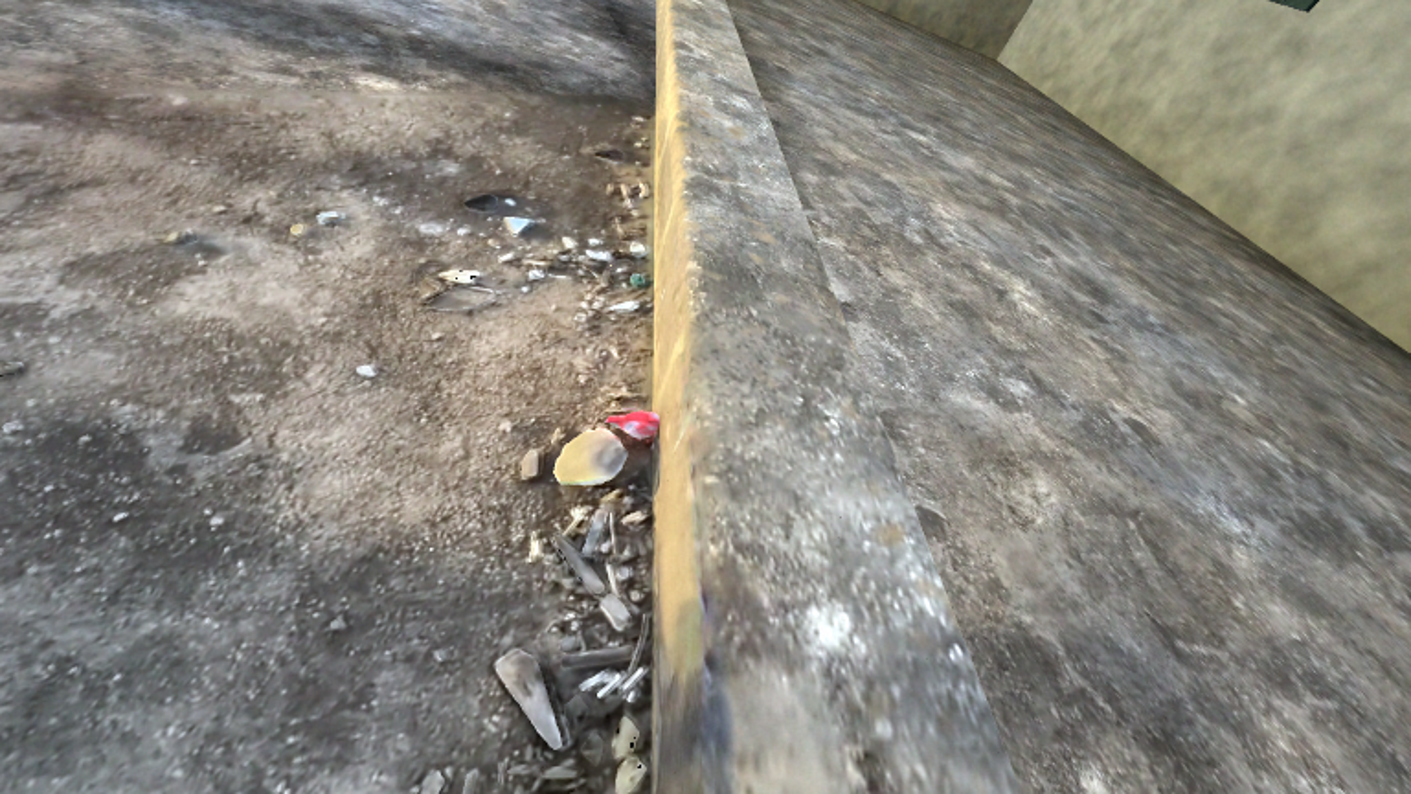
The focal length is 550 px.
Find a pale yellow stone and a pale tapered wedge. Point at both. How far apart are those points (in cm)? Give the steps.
Pale yellow stone: at (585, 462), depth ~ 79.2 cm
Pale tapered wedge: at (517, 664), depth ~ 61.9 cm
Difference across the image ~ 21.1 cm
Depth difference = 79.2 - 61.9 = 17.3 cm
Total distance = sqrt(difference across the image**2 + depth difference**2) = sqrt(21.1**2 + 17.3**2) = 27.3 cm
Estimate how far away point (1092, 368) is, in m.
1.18
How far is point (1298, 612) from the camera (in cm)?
82.9
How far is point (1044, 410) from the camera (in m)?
0.99
